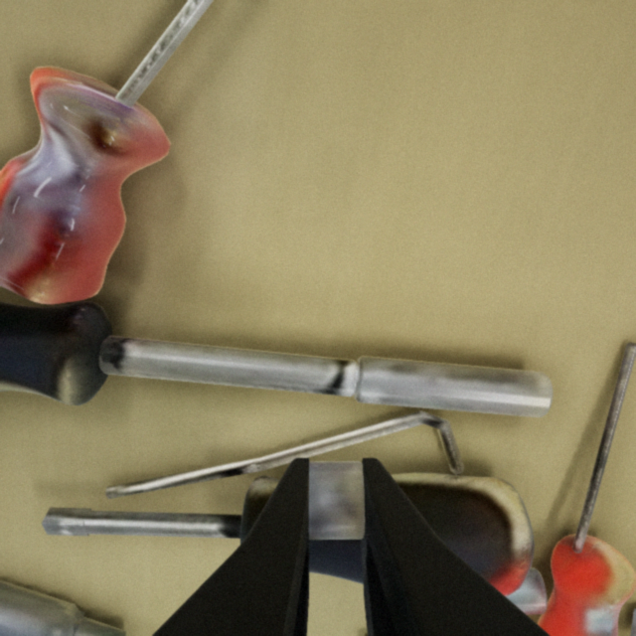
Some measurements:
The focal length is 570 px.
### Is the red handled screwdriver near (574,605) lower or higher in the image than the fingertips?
Lower

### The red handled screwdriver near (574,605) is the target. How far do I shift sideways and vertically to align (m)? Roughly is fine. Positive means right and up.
+0.07, -0.07

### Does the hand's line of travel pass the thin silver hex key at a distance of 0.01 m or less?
No

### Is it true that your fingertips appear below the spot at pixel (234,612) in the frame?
No

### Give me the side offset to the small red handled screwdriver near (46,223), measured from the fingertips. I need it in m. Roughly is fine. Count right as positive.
-0.05

